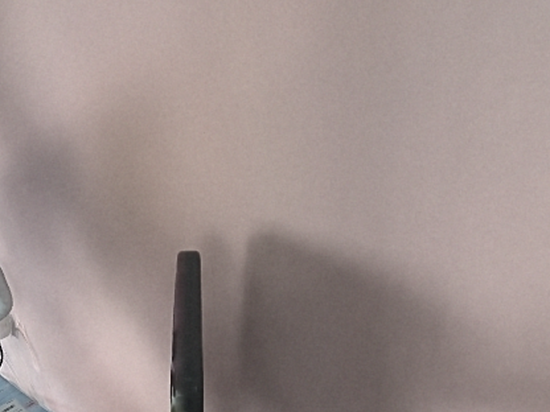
1. What depth does the camera see the spot at (193,392) at? A rough figure will do. Tell me briefly.
The camera is 0.14 meters from the spot at (193,392).
2. Where along the depth axis is the smartphone @ (181,400), counting from the camera? A rough figure will do. Tell me briefly.
That's 0.13 meters.
3. Which of the two, the spot at (188,303) or the spot at (179,402), is further from the camera? Tell me briefly.
The farther one is the spot at (188,303).
4. How far from the camera would you say the spot at (185,390) is? A rough figure will do. Tell me briefly.
Looks like 0.13 meters.
5. How far is the spot at (3,388) from where the picture was taken? A rough figure will do. Tell me briefly.
Roughly 0.73 meters from the viewpoint.
6. How far is the spot at (201,394) from where the picture was taken? A rough figure will do. Tell me briefly.
The spot at (201,394) sits about 0.14 meters away.
7. I want to know how far the smartphone @ (181,400) is from the spot at (188,303). A rough figure will do. Tell me briefly.
Around 0.03 meters, point to point.
